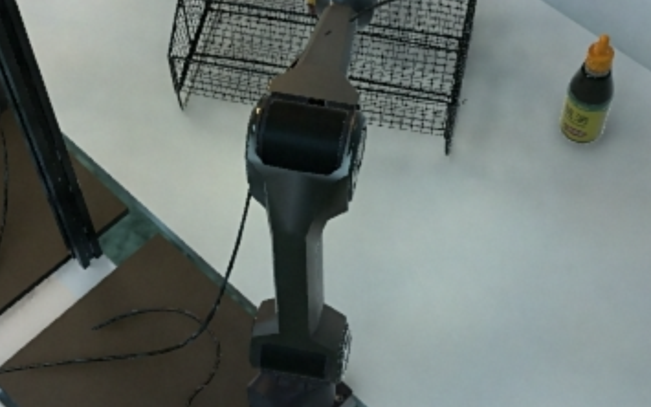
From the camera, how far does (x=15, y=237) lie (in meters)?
1.48

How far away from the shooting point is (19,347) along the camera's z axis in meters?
1.42

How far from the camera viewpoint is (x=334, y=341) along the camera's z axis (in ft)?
4.00

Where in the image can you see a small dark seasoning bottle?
[580, 103]

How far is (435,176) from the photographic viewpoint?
154.6cm

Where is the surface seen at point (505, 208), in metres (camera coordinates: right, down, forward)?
(0.219, 0.005, 1.521)

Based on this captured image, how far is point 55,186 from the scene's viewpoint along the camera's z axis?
1.31 meters

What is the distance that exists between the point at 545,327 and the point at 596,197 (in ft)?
0.63

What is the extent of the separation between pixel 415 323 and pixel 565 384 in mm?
181

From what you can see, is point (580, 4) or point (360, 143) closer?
point (360, 143)

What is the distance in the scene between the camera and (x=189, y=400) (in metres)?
1.33

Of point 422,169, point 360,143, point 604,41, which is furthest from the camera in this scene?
point 422,169

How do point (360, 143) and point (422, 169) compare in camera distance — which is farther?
point (422, 169)

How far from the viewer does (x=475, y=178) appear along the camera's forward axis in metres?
1.54

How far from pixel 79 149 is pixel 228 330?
1.138 feet

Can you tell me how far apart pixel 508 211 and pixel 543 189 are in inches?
2.16

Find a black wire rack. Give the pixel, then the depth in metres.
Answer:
[198, 55], 1.597 metres

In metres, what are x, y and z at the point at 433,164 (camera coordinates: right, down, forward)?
(0.136, -0.050, 1.557)

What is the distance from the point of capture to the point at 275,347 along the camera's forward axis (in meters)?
1.24
